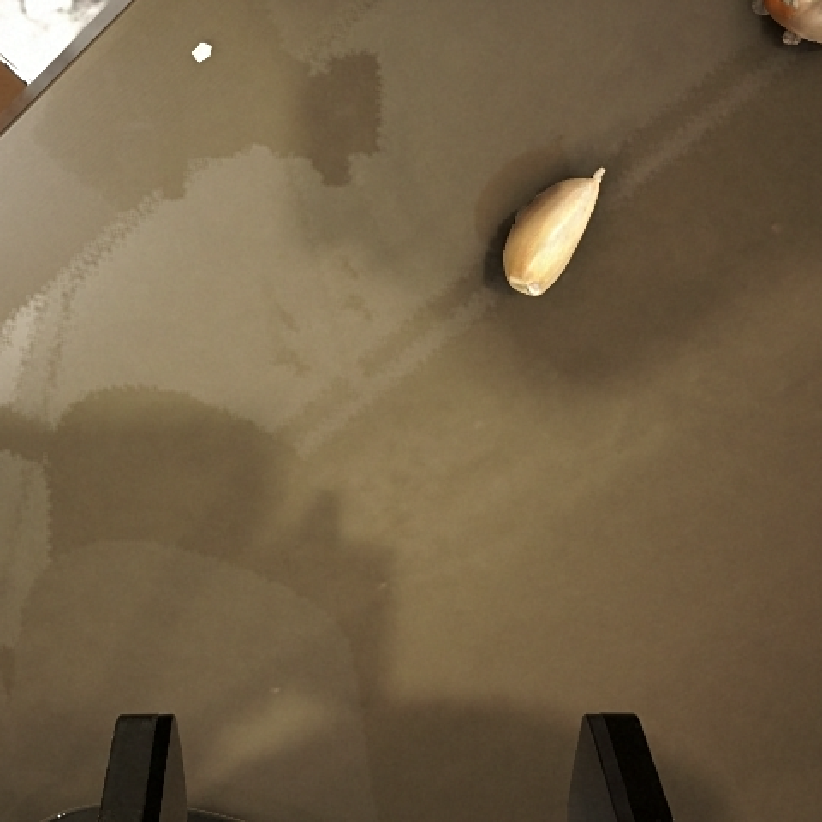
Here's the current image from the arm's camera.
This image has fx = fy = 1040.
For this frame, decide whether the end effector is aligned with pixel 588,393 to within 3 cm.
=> Nope
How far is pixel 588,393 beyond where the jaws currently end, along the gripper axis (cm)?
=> Around 13.5 cm to go.
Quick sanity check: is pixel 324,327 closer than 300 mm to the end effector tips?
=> Yep
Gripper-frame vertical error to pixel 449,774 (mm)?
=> For the arm to point straight at pixel 449,774, its up/down shift in gripper coordinates is 161 mm down.
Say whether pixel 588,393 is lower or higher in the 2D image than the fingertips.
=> In the 2D image, pixel 588,393 appears higher than the fingertips.
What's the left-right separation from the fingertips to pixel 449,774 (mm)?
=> Maybe 33 mm to the right.
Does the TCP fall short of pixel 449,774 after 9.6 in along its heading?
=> Nope
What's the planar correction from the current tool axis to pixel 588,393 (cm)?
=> Move the gripper 6.1 cm to the right and 2.2 cm down.
